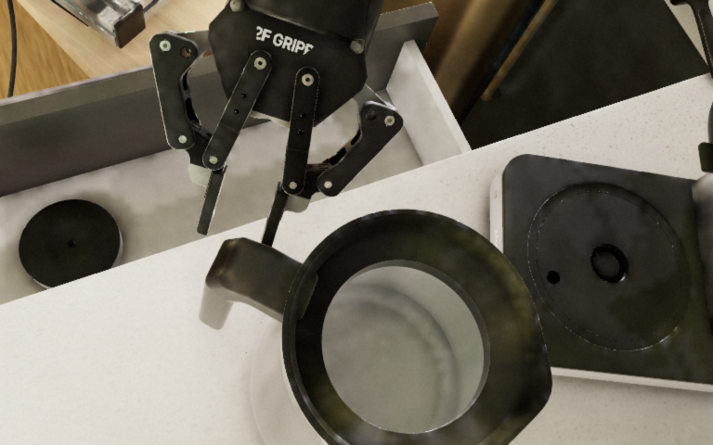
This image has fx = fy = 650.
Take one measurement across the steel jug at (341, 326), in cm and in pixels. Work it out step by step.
Actual span ≈ 20.1 cm
Opposite edges: (209, 326), (541, 326)
Span in the image = 541 − 209 = 332 px
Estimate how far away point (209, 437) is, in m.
0.445
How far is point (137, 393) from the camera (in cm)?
44.7
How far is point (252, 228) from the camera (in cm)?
50.6
